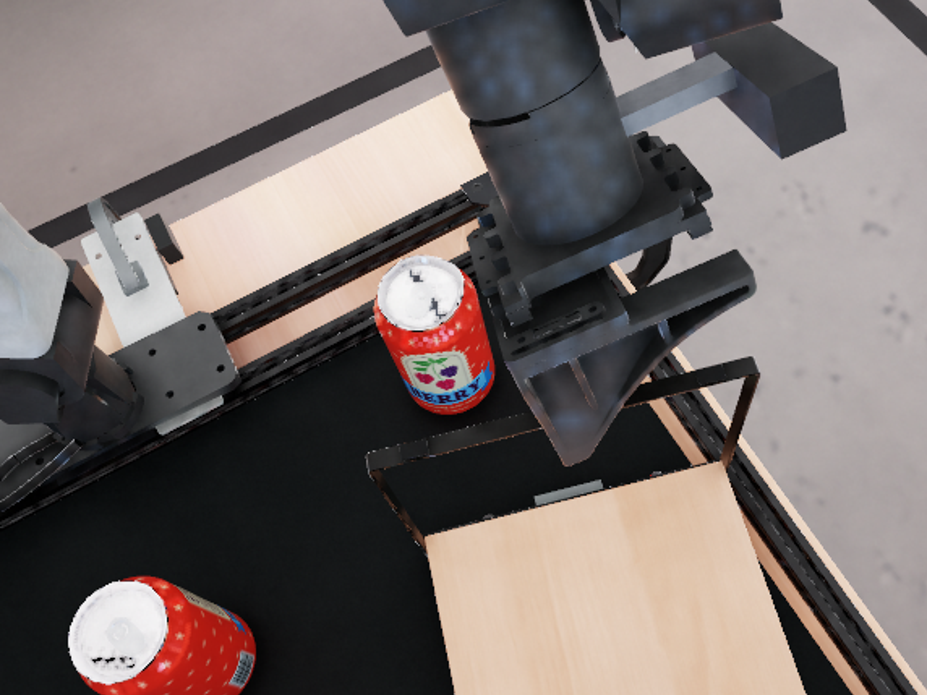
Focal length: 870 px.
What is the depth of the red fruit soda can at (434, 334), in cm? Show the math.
Physical size ≈ 6.4 cm
Opposite edges: (387, 346), (483, 322)
Size in pixels = √((483 − 387)² + (346 − 322)²) = 99 px
Depth = focal length × physical size / size in pixels = 870 × 6.4 / 99 = 56.2 cm
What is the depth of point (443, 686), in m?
0.557
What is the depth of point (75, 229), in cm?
180.0
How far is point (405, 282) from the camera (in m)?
0.541
